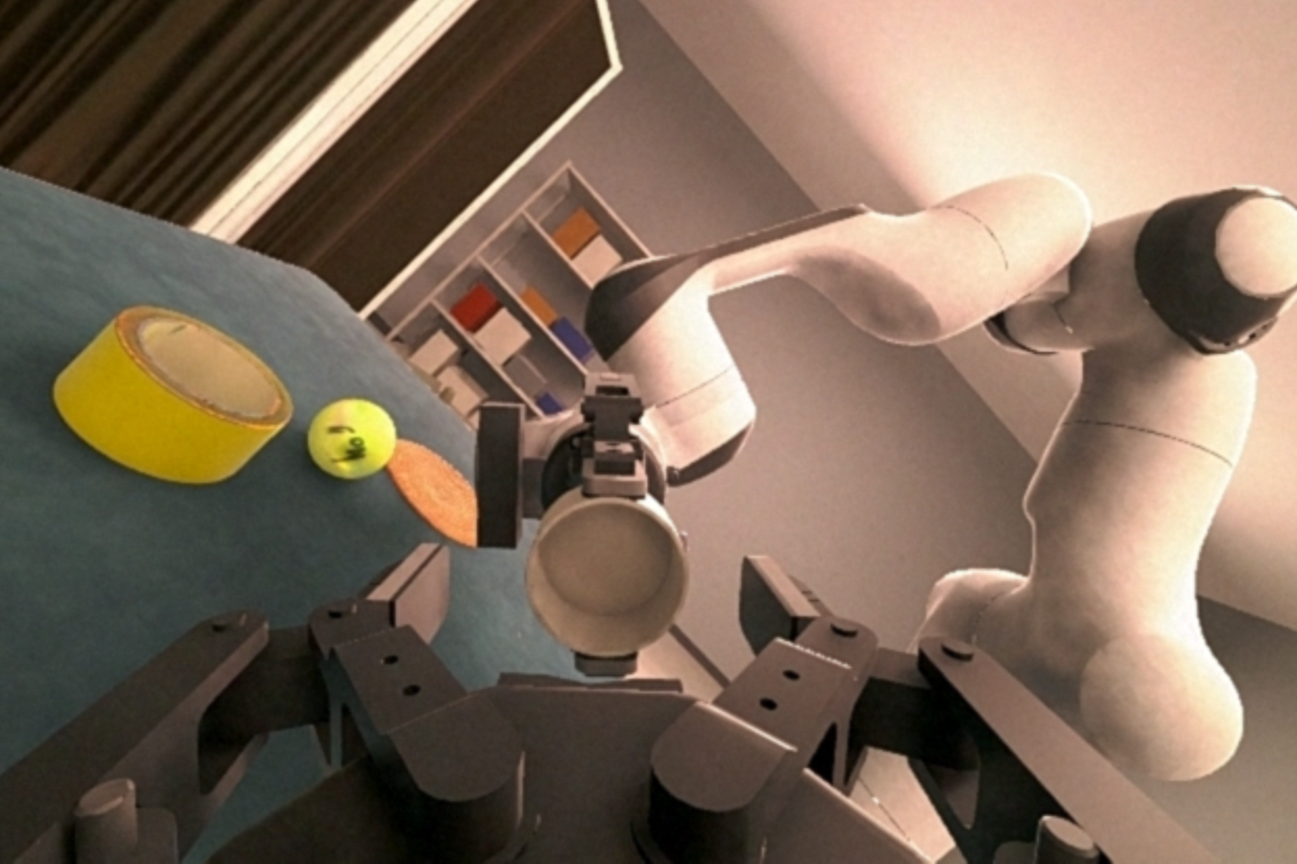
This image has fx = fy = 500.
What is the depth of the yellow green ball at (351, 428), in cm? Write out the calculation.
Real span ≈ 6.3 cm
Opposite edges: (351, 400), (351, 478)
Span in pixels = 478 − 400 = 78 px
Depth = focal length × real span ÷ span in pixels = 500 × 6.3 ÷ 78 = 40.4 cm
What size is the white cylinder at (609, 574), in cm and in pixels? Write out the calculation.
Real span ≈ 5.4 cm
Opposite edges: (527, 564), (688, 584)
Span in pixels = √((688 − 527)² + (584 − 564)²) = 162 px
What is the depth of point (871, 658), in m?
0.092
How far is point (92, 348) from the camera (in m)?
0.263
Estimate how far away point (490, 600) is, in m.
0.468
